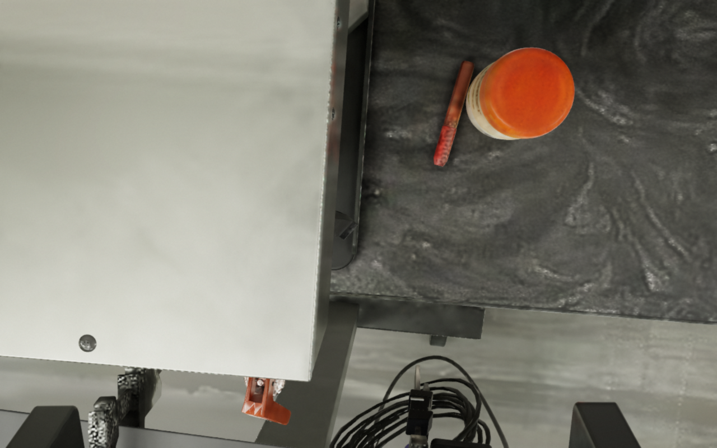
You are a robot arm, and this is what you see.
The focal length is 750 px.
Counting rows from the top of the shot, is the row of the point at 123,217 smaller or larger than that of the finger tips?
smaller
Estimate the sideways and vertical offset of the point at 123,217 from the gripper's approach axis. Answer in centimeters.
left by 10.5 centimeters / down by 3.1 centimeters
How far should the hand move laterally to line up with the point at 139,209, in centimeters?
left by 9.7 centimeters
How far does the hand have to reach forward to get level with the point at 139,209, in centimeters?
21.0 centimeters
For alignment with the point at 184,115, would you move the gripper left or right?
left
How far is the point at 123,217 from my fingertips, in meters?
0.236 meters
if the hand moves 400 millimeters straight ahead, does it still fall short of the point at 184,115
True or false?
false
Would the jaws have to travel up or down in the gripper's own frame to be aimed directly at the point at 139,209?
down
